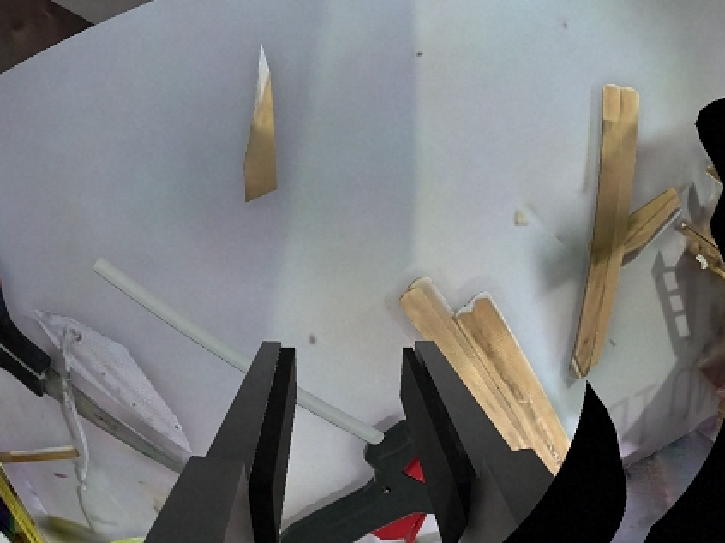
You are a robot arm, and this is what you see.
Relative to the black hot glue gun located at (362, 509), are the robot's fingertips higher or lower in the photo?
The robot's fingertips are higher in the photo.
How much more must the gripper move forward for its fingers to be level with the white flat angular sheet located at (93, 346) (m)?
Something like 0.094 metres.
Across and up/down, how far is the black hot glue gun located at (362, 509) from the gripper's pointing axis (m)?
Go 0.012 metres to the right and 0.116 metres down.
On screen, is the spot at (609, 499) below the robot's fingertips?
Yes.
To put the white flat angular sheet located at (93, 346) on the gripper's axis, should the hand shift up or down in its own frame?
To aim directly at the white flat angular sheet located at (93, 346), the end effector must shift, in its own frame, down.
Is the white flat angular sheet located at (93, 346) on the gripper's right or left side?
Left, as far as I can tell.
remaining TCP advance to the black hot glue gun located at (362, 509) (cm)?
Still 7.7 centimetres.
